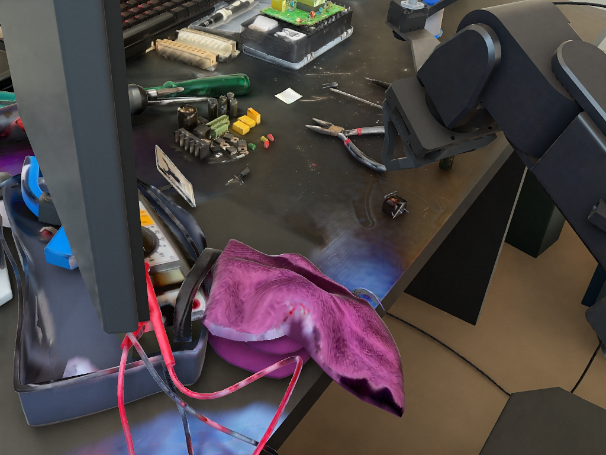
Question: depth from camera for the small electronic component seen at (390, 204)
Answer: 28.1in

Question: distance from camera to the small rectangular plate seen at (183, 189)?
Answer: 28.0in

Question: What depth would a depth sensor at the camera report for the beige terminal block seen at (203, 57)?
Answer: 36.5in

